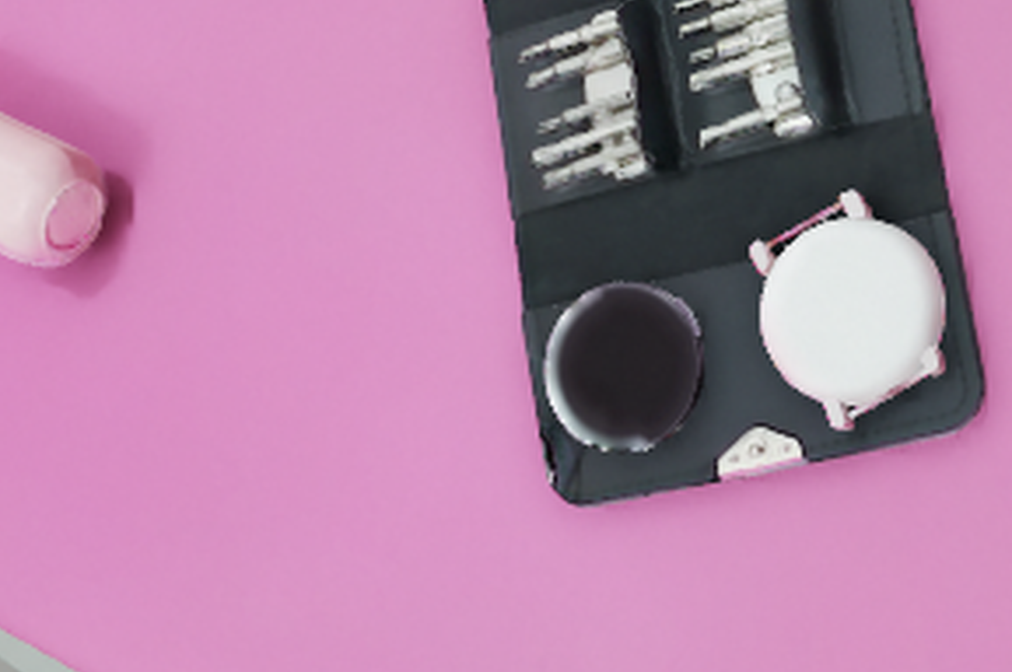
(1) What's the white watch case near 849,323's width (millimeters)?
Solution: 42 millimeters
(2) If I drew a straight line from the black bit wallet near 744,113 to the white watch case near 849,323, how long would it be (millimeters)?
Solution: 60 millimeters
